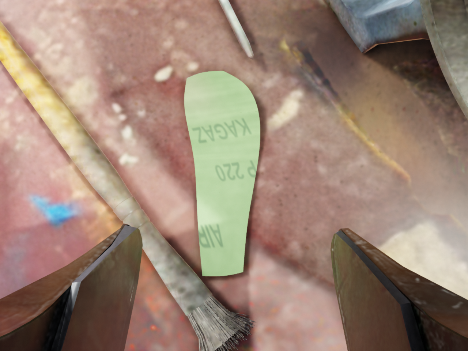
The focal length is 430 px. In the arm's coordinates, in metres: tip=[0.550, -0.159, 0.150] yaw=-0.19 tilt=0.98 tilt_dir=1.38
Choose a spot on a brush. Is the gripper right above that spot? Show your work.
Brush: pixel (86, 152)
Going straight down, the gripper lands at: (233, 224)
Error right in the image ≈ -0.065 m
Error up in the image ≈ 0.030 m
Image right, in the arm's axes = (cos(yaw), sin(yaw)) = (cos(-0.19), sin(-0.19)) = (0.982, -0.189)
Image up, in the arm's axes = (-sin(yaw), cos(yaw)) = (0.189, 0.982)
Move = error right * image right + error up * image up = -0.065 * (0.982, -0.189) + 0.030 * (0.189, 0.982) = (-0.058, 0.042) m
New position = tip + move = (0.550, -0.159) + (-0.058, 0.042) = (0.492, -0.117) m
Distance to move = sqrt((-0.058)^2 + 0.042^2) = 0.072 m
Lined up (within 0.02 m)? 0.072 >= 0.02, so no
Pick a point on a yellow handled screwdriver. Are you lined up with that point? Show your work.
Yellow handled screwdriver: pixel (238, 34)
Going straight down, the gripper lands at: (233, 224)
Error right in the image ≈ 0.001 m
Error up in the image ≈ 0.086 m
Image right, in the arm's axes = (cos(yaw), sin(yaw)) = (cos(-0.19), sin(-0.19)) = (0.982, -0.189)
Image up, in the arm's axes = (-sin(yaw), cos(yaw)) = (0.189, 0.982)
Move = error right * image right + error up * image up = 0.001 * (0.982, -0.189) + 0.086 * (0.189, 0.982) = (0.017, 0.084) m
New position = tip + move = (0.550, -0.159) + (0.017, 0.084) = (0.567, -0.075) m
Distance to move = sqrt(0.017^2 + 0.084^2) = 0.086 m
Lined up (within 0.02 m)? 0.086 >= 0.02, so no
